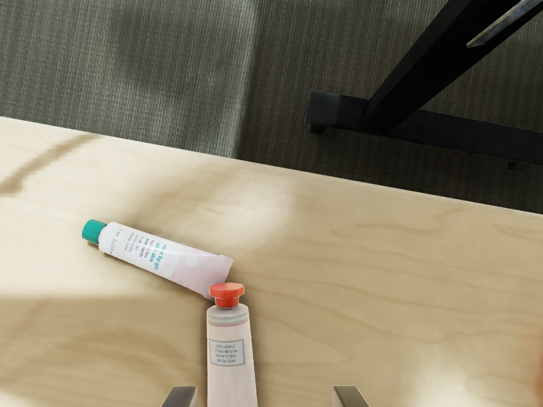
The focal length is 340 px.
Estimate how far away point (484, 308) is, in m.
0.176
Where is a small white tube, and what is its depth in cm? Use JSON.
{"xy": [185, 270], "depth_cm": 16.9}
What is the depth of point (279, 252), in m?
0.176
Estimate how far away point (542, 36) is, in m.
0.943
